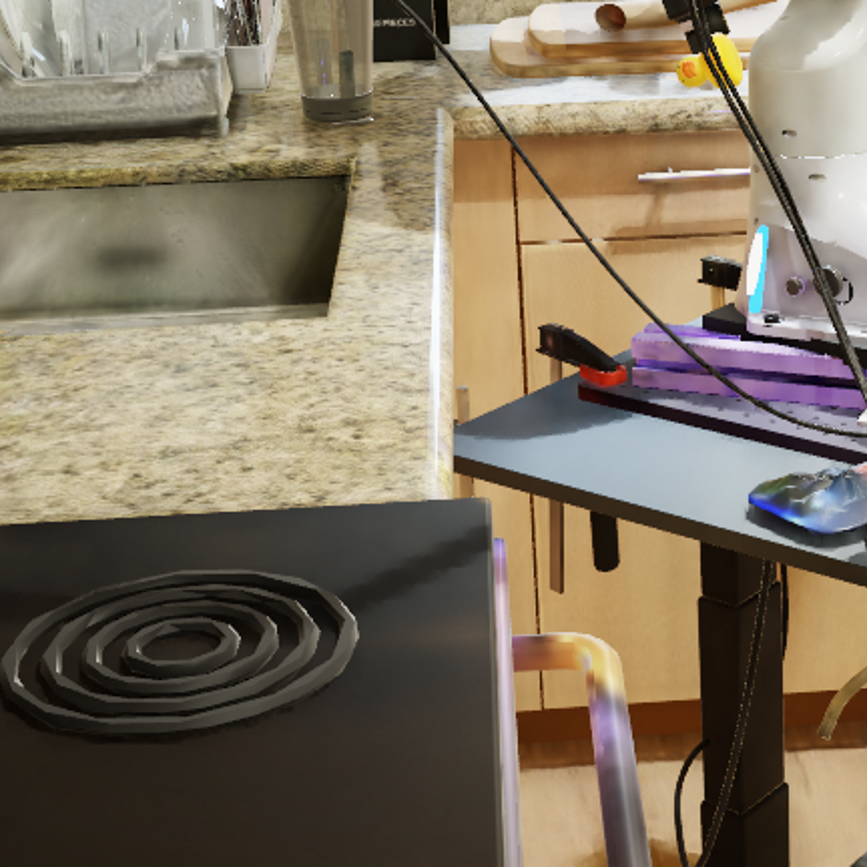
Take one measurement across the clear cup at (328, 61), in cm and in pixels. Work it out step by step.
Real size ≈ 7.9 cm
Endpoints: (295, 61), (370, 61)
Size in the image = 370 - 295 = 75 px
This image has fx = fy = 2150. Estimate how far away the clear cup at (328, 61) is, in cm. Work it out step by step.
Distance from the camera = focal length * real size / size in the image = 2150 * 7.9 / 75 = 226.5 cm
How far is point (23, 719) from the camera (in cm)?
103.6
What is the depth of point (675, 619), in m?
2.607
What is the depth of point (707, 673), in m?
1.996
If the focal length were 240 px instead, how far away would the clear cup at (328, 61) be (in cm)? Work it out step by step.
Distance from the camera = focal length * real size / size in the image = 240 * 7.9 / 75 = 25.3 cm
